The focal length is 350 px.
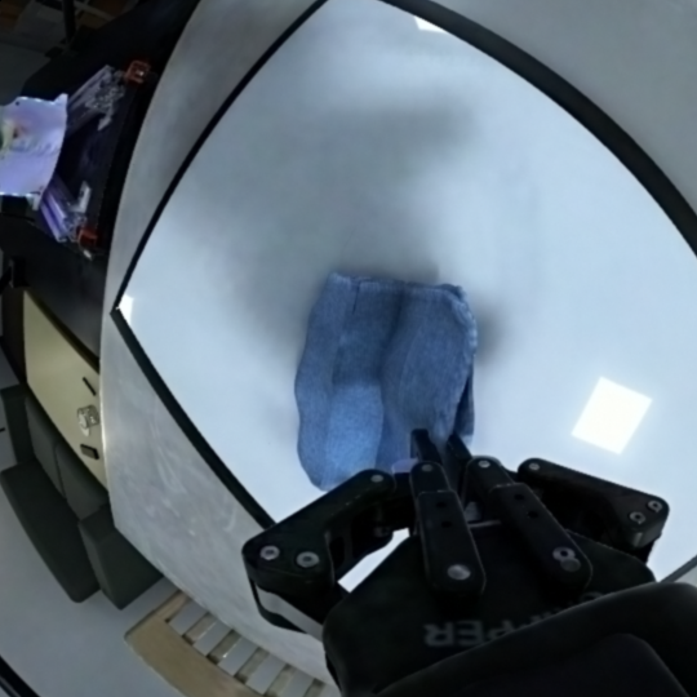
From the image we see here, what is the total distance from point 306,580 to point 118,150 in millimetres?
535

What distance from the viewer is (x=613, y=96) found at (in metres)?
0.143

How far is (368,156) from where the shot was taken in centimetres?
20.6

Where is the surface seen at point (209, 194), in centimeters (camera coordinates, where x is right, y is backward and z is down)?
(-11.9, -26.0, -13.0)

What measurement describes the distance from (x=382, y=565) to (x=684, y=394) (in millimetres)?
225

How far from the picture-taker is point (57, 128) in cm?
30.0

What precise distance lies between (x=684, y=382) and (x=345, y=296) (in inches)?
9.08

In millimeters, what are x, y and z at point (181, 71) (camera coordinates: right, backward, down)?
(-193, -273, -310)

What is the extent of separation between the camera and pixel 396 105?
0.191m

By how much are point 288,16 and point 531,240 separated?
0.991ft

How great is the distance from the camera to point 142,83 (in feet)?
1.065

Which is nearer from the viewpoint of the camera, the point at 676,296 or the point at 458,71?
the point at 676,296

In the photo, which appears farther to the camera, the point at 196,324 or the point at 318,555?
the point at 196,324

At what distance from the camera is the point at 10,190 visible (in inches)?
11.81

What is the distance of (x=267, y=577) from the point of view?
6.9cm

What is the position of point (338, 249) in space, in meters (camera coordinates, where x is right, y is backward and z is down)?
(-0.007, -0.226, -0.066)

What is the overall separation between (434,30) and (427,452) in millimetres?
271

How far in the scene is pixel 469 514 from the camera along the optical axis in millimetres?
103

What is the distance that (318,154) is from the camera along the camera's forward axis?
0.717ft

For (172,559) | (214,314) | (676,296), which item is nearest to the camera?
(676,296)

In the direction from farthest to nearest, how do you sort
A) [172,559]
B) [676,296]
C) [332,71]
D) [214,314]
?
[172,559] > [214,314] > [332,71] > [676,296]

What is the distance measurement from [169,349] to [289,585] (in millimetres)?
294

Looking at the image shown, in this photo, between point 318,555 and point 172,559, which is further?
point 172,559
